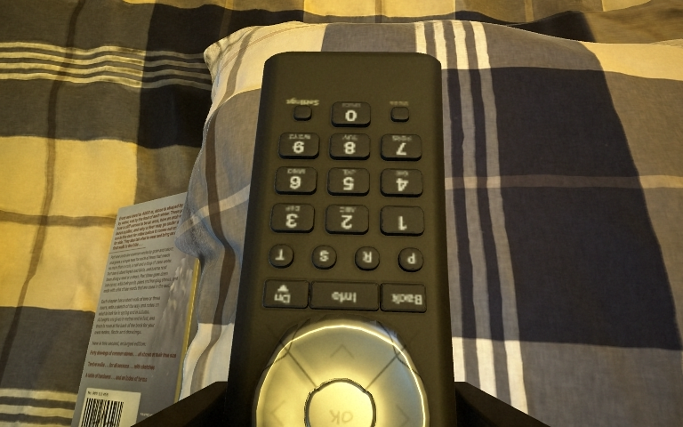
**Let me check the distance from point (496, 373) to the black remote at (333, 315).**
114 millimetres

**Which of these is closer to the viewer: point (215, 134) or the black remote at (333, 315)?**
the black remote at (333, 315)

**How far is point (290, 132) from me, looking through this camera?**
110 millimetres

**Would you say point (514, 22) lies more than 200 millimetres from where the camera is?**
yes

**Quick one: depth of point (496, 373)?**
175 millimetres

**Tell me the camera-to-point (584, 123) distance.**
220 millimetres

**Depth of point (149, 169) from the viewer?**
384 millimetres

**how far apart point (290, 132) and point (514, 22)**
399 millimetres

